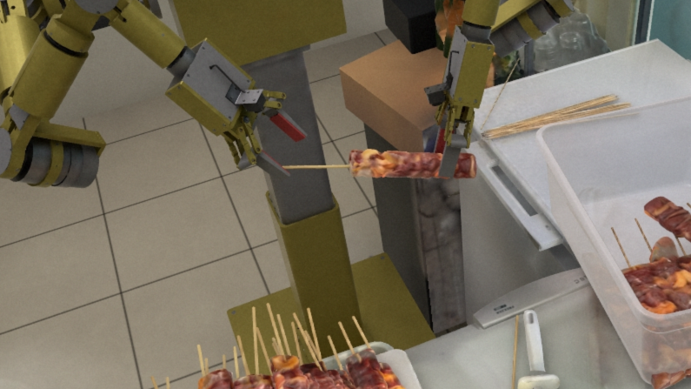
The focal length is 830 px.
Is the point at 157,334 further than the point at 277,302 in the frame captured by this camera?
Yes

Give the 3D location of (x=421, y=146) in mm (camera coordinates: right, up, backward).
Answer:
(182, 115, -1986)

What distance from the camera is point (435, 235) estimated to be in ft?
7.36

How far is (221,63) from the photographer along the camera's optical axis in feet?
3.77

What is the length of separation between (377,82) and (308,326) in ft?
2.11

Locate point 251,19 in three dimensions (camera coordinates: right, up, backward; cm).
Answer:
(-16.8, 31.3, -150.1)

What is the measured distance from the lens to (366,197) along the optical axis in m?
3.11

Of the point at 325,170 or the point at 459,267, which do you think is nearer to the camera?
the point at 325,170

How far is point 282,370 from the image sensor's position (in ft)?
3.79

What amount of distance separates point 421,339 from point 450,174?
1.05 metres

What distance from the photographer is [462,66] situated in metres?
1.16

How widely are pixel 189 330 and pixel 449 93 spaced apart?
1.75m

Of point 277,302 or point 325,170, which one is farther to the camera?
point 277,302

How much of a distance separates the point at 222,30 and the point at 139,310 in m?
1.56

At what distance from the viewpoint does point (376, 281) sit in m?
2.39

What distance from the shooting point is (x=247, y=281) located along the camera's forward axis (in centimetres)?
285.5

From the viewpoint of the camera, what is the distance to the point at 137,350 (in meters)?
2.68
